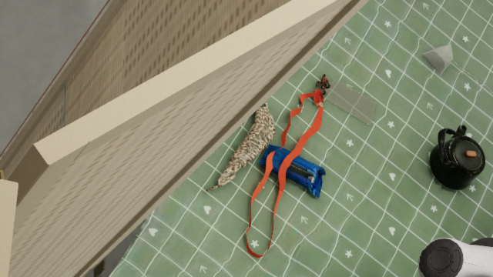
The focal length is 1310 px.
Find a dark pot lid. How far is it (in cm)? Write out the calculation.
Pixel: (471, 156)
Endpoints: (455, 146), (481, 164)
Apparent span = √((481 − 455)² + (164 − 146)²) = 32 px
True span ≈ 5.9 cm
Depth = focal length × true span ÷ apparent span = 1310 × 5.9 ÷ 32 = 241.5 cm
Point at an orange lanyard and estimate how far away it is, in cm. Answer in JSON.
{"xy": [293, 154], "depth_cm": 221.7}
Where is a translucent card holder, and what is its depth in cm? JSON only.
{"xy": [364, 110], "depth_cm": 235.5}
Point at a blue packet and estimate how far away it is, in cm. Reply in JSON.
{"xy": [298, 171], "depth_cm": 221.0}
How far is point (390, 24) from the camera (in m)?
2.48
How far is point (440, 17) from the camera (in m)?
2.54
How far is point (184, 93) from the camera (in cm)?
103.5
